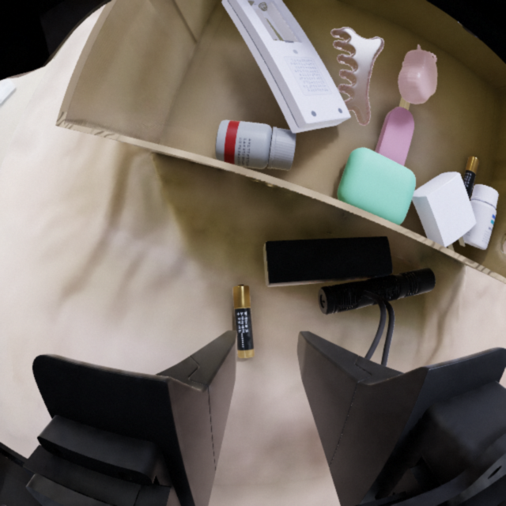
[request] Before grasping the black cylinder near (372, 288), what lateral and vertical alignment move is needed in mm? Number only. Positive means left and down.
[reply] -70, -9
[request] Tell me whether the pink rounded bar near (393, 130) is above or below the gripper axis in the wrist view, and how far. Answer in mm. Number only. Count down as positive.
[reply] -116
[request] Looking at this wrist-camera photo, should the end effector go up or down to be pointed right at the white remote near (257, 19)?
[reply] up
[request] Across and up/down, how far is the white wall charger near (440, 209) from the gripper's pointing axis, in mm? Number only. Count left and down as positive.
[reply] -123, -62
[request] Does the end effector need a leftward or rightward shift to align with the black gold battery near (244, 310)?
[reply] left
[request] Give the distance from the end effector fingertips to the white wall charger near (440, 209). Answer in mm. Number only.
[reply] 145
